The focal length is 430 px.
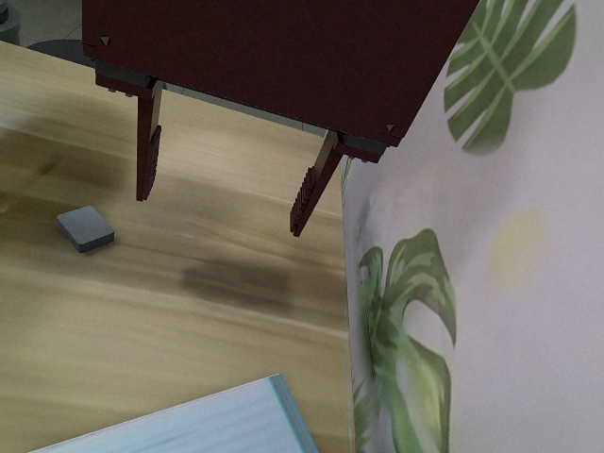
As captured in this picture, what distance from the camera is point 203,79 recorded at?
0.669ft

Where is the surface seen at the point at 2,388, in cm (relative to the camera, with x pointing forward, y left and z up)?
(23.9, 16.7, -9.0)

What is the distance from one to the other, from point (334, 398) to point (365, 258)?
0.186m

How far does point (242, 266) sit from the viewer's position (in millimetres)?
359

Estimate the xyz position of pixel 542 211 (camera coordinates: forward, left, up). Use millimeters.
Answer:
(238, -134, 8)

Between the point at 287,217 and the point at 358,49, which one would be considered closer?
the point at 358,49

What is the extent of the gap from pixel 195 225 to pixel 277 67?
20.8 centimetres

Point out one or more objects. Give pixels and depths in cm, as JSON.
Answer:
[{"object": "gray eraser", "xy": [85, 223], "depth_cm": 32.7}]

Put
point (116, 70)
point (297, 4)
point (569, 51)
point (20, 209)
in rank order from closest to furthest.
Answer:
point (297, 4), point (116, 70), point (569, 51), point (20, 209)

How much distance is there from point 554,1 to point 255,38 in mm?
205

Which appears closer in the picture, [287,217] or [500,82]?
[500,82]

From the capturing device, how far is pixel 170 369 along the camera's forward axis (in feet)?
0.907

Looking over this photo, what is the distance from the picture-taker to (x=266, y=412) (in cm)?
27.0

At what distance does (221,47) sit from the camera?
194 mm

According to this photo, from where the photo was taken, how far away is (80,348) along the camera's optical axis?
268mm

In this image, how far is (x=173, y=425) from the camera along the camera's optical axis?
0.248 meters

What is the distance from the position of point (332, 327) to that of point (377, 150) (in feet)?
0.533

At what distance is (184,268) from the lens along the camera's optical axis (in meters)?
0.339
